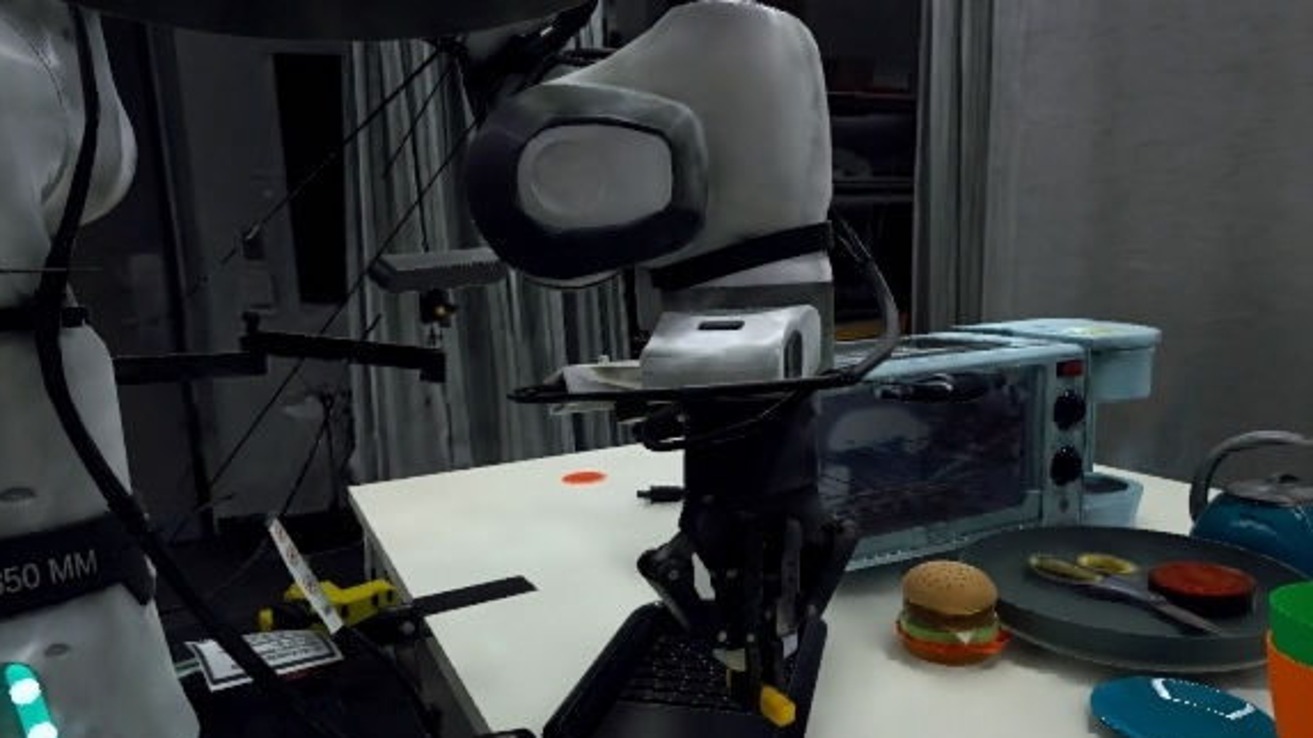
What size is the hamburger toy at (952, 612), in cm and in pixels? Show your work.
True size ≈ 7.6 cm
Edge pixels: (952, 562), (952, 666)
Size in pixels = 666 − 562 = 104 px
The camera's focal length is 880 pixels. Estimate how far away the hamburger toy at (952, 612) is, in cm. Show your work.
Distance from the camera = focal length × true size ÷ size in pixels = 880 × 7.6 ÷ 104 = 64.3 cm
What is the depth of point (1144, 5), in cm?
132.7
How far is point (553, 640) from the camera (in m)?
0.726
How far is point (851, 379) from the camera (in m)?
0.291
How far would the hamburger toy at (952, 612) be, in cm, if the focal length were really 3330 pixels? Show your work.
Distance from the camera = focal length × true size ÷ size in pixels = 3330 × 7.6 ÷ 104 = 243.3 cm
